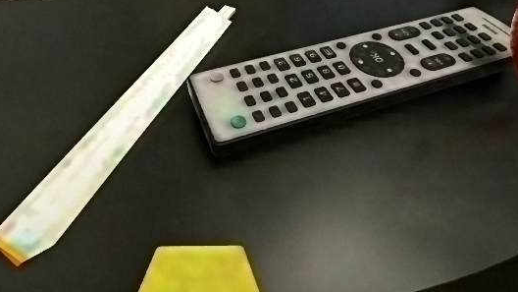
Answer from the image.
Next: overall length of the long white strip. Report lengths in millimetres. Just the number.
194
